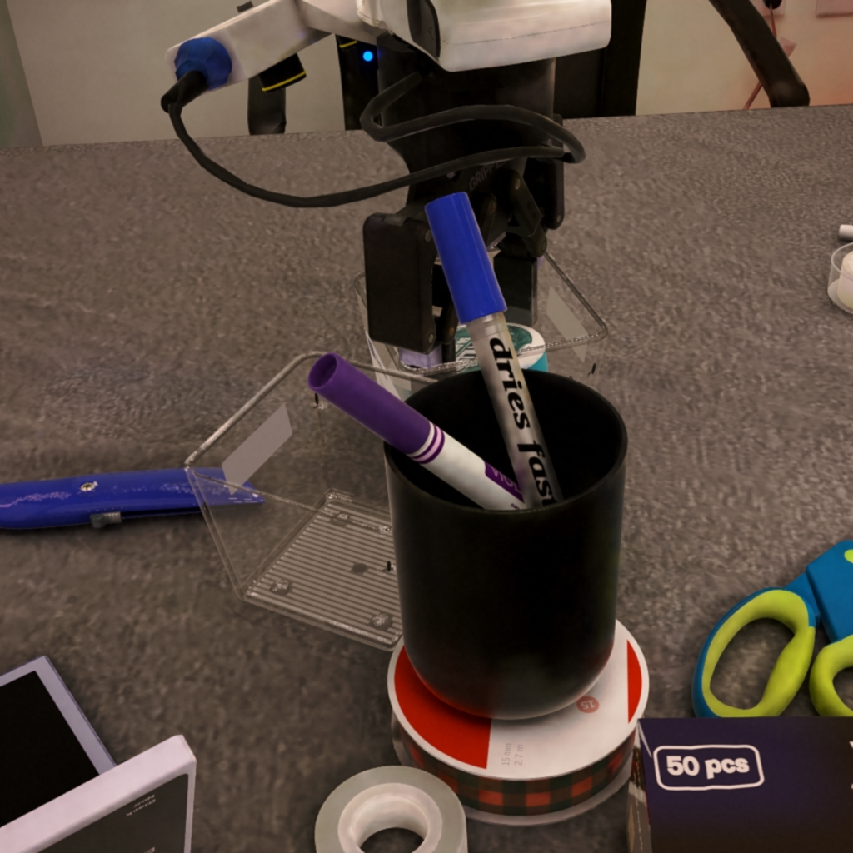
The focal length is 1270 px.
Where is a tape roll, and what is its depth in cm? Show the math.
Pixel: (395, 786)
Edges: (320, 809), (462, 809)
Apparent span = 462 - 320 = 142 px
True span ~ 5.0 cm
Depth = focal length * true span / apparent span = 1270 * 5.0 / 142 = 44.7 cm
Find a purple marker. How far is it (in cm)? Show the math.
Pixel: (476, 483)
Edges: (459, 491), (482, 459)
Apparent span = sqrt((482 - 459)**2 + (491 - 459)**2) = 39 px
True span ~ 1.4 cm
Depth = focal length * true span / apparent span = 1270 * 1.4 / 39 = 45.6 cm
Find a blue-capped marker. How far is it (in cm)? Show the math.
Pixel: (495, 346)
Edges: (496, 417), (532, 405)
Apparent span = sqrt((532 - 496)**2 + (417 - 405)**2) = 38 px
True span ~ 1.4 cm
Depth = focal length * true span / apparent span = 1270 * 1.4 / 38 = 46.8 cm
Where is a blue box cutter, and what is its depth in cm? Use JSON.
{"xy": [160, 496], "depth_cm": 60.5}
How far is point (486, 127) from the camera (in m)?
0.520
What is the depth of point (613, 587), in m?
0.446
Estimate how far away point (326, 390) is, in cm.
39.8
